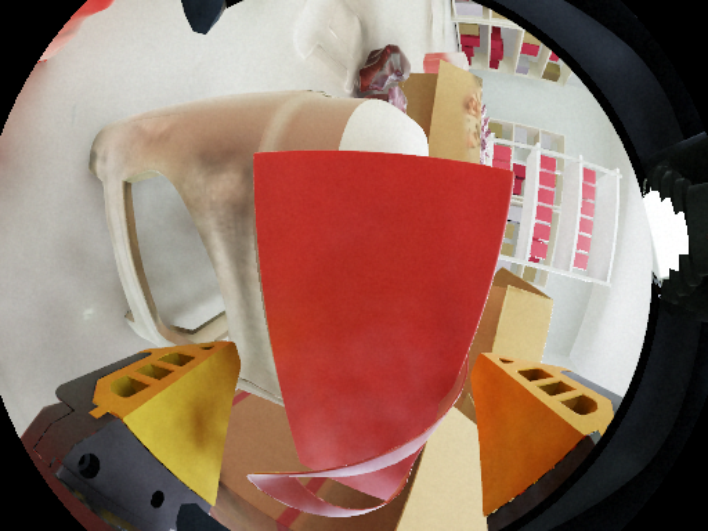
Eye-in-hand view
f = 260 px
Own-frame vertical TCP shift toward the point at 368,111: up
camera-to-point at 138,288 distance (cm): 18
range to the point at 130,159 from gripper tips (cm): 21
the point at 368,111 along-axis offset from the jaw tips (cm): 5
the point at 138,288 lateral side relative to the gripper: left
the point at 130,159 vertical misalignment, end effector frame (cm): up 9
